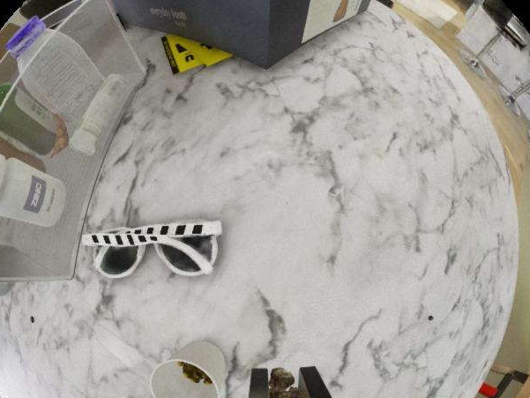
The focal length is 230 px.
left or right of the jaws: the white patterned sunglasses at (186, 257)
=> Left
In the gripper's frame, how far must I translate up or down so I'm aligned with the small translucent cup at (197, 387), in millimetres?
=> Down 44 mm
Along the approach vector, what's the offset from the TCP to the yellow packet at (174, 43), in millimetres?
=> 79 mm
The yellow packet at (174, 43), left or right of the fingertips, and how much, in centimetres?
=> Left 12.3 cm
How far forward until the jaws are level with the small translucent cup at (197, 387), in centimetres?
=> 6.7 cm
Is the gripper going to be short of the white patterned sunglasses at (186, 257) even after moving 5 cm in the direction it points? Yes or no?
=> Yes
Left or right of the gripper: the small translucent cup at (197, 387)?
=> Left
